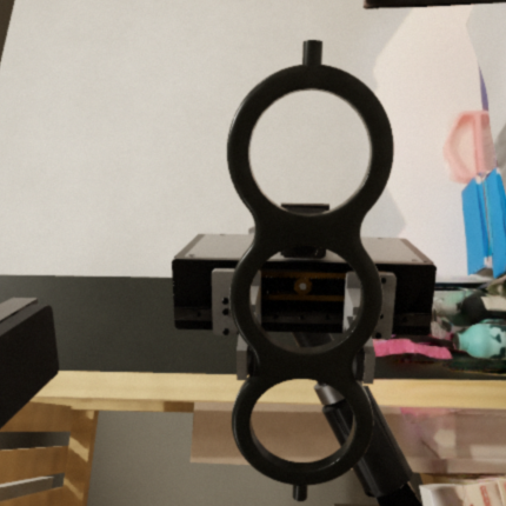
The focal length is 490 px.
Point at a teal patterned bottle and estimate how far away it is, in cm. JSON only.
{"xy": [486, 347], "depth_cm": 87.2}
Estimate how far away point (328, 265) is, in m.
0.280
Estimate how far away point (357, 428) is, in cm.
20.4
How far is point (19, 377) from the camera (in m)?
0.071
